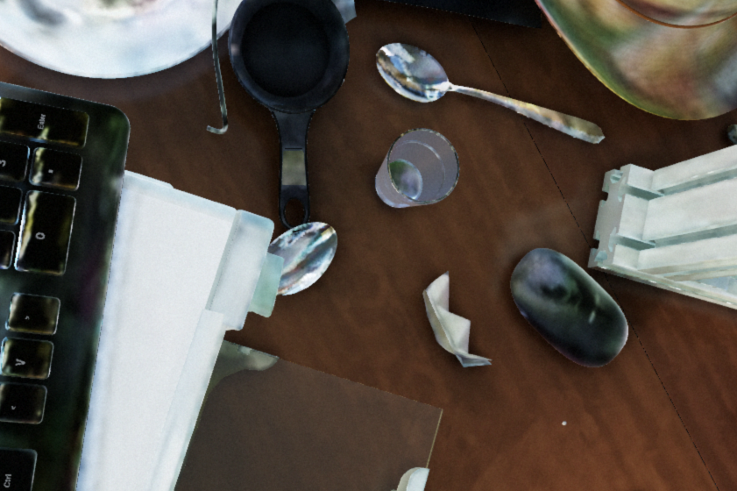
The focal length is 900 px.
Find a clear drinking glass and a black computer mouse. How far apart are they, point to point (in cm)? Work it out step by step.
Clear drinking glass: pixel (417, 181), depth ≈ 66.5 cm
Black computer mouse: pixel (546, 292), depth ≈ 66.1 cm
Offset in the image plane ≈ 12.5 cm
Depth offset = 66.5 − 66.1 = 0.4 cm
Straight-line distance = √(offset in the image plane² + depth offset²) = √(12.5² + 0.4²) = 12.5 cm
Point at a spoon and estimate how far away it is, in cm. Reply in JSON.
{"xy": [400, 63], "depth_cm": 67.2}
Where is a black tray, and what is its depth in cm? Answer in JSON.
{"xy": [510, 3], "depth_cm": 68.9}
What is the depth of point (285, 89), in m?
0.648
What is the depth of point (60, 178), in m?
0.395
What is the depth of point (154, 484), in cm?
41.1
